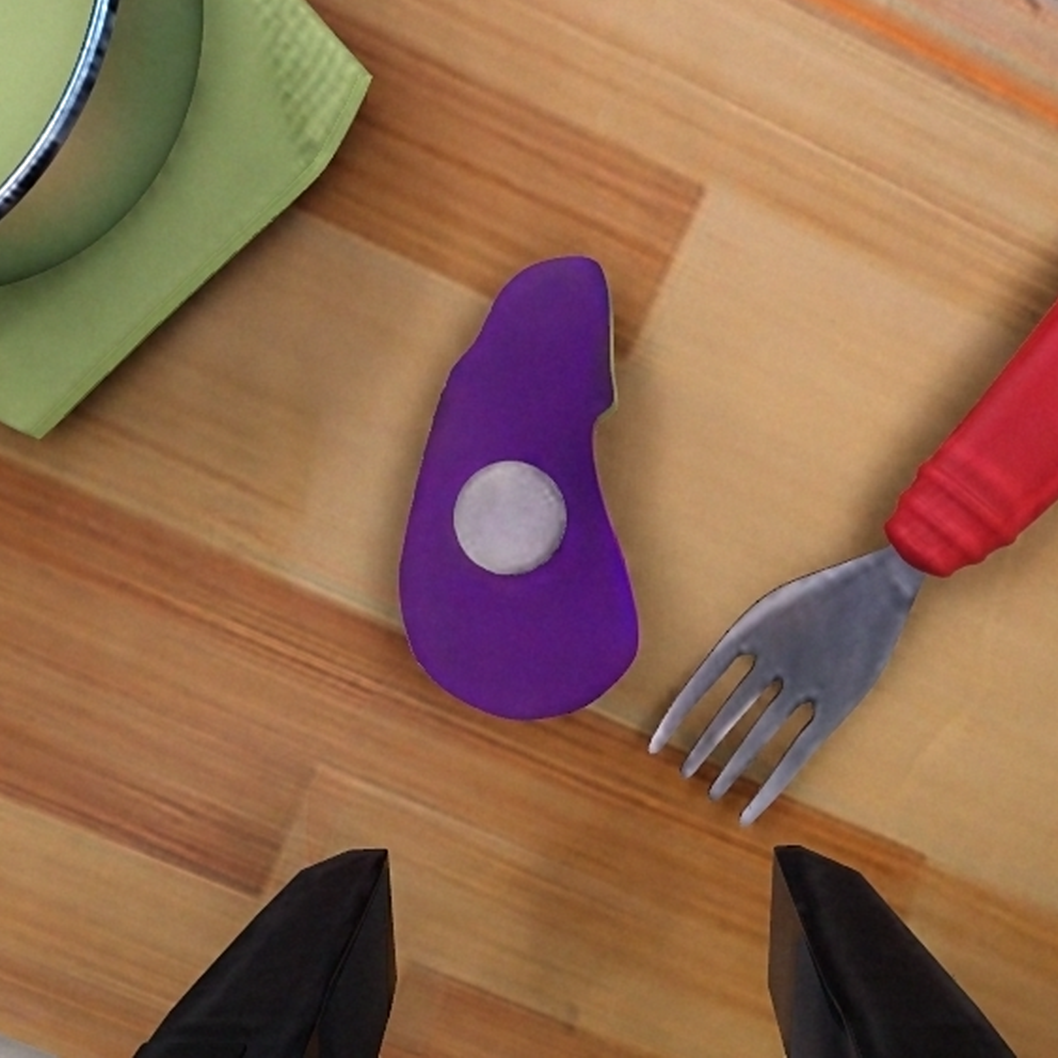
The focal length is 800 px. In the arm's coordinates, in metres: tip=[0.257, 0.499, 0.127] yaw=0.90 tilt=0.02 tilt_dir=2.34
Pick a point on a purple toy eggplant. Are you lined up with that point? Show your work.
Purple toy eggplant: at (490, 573)
Going straight down, the gripper lands at: (586, 804)
Error right in the picture ≈ -0.014 m
Error up in the picture ≈ 0.048 m
Picture right, in the arm's axes = (cos(yaw), sin(yaw)) = (cos(0.90), sin(0.90)) = (0.622, 0.783)
Picture up, in the arm's axes = (-sin(yaw), cos(yaw)) = (-0.783, 0.622)
Move = error right × picture right + error up × picture up = -0.014 × (0.622, 0.783) + 0.048 × (-0.783, 0.622) = (-0.046, 0.019) m
New position = tip + move = (0.257, 0.499) + (-0.046, 0.019) = (0.211, 0.518) m
Distance to move = √((-0.046)² + 0.019²) = 0.050 m
Lined up (within 0.02 m)? 0.050 ≥ 0.02, so no
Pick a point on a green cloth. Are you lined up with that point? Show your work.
Green cloth: at (287, 87)
Going straight down, the gripper lands at: (586, 804)
Error right in the picture ≈ -0.042 m
Error up in the picture ≈ 0.119 m
Picture right, in the arm's axes = (cos(yaw), sin(yaw)) = (cos(0.90), sin(0.90)) = (0.622, 0.783)
Picture up, in the arm's axes = (-sin(yaw), cos(yaw)) = (-0.783, 0.622)
Move = error right × picture right + error up × picture up = -0.042 × (0.622, 0.783) + 0.119 × (-0.783, 0.622) = (-0.119, 0.041) m
New position = tip + move = (0.257, 0.499) + (-0.119, 0.041) = (0.138, 0.540) m
Distance to move = √((-0.119)² + 0.041²) = 0.126 m
Lined up (within 0.02 m)? 0.126 ≥ 0.02, so no
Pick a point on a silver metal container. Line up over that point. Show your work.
Silver metal container: at (106, 162)
Going straight down, the gripper lands at: (586, 804)
Error right in the picture ≈ -0.061 m
Error up in the picture ≈ 0.105 m
Picture right, in the arm's axes = (cos(yaw), sin(yaw)) = (cos(0.90), sin(0.90)) = (0.622, 0.783)
Picture up, in the arm's axes = (-sin(yaw), cos(yaw)) = (-0.783, 0.622)
Move = error right × picture right + error up × picture up = -0.061 × (0.622, 0.783) + 0.105 × (-0.783, 0.622) = (-0.120, 0.018) m
New position = tip + move = (0.257, 0.499) + (-0.120, 0.018) = (0.137, 0.517) m
Distance to move = √((-0.120)² + 0.018²) = 0.121 m
Already lined up (within 0.02 m)? 0.121 ≥ 0.02, so no
